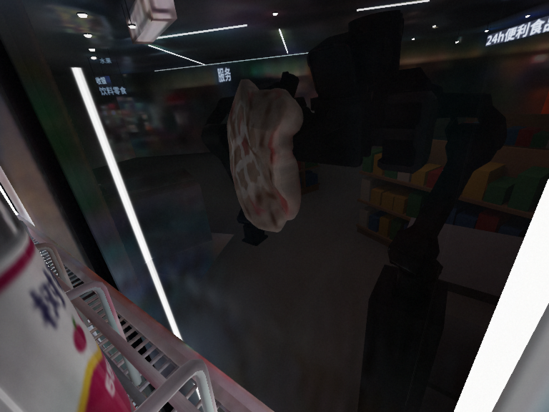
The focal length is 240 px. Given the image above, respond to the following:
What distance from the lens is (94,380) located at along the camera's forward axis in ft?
0.25

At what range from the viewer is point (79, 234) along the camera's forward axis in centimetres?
44.9

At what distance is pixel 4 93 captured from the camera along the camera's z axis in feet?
1.15

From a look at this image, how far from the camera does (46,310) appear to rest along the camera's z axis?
0.06 metres

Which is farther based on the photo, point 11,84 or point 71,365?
point 11,84

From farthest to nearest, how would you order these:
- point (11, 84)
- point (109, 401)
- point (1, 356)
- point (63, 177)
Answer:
1. point (63, 177)
2. point (11, 84)
3. point (109, 401)
4. point (1, 356)

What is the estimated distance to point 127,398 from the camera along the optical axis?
0.325 ft

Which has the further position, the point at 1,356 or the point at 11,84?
the point at 11,84

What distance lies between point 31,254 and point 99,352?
0.144 feet

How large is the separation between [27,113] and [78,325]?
463 millimetres

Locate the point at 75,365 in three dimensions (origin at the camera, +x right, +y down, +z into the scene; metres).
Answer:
(-0.057, 0.046, 0.069)

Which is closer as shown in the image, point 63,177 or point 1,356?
point 1,356

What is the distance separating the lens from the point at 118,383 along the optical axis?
0.09 metres

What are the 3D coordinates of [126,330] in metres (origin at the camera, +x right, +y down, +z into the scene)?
(-0.340, 0.286, 0.555)

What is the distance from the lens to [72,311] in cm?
7.6

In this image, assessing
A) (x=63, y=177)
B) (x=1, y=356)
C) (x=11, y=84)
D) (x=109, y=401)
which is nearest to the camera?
(x=1, y=356)

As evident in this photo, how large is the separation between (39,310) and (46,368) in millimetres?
14

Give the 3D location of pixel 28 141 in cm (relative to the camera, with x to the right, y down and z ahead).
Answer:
(-38.6, -10.1, 37.9)

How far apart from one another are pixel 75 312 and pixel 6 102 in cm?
48.3

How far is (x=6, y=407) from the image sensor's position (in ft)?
0.17

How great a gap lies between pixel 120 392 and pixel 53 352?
4.4cm

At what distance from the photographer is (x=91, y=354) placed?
0.08 meters
